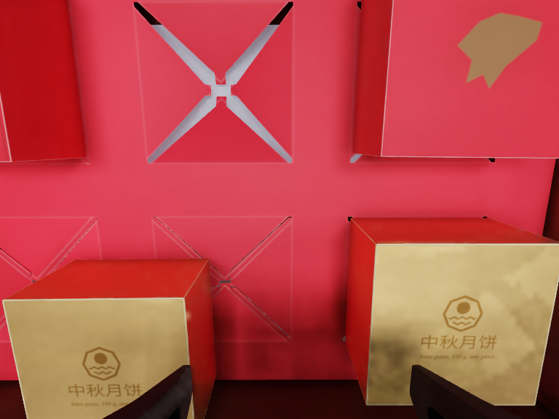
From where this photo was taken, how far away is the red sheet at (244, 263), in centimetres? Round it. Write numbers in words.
eighteen centimetres
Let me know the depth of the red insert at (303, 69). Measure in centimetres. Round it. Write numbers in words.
sixteen centimetres
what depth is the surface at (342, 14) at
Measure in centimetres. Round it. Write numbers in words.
sixteen centimetres
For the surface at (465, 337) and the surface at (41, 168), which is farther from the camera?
the surface at (41, 168)
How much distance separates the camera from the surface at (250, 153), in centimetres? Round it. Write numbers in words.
seventeen centimetres
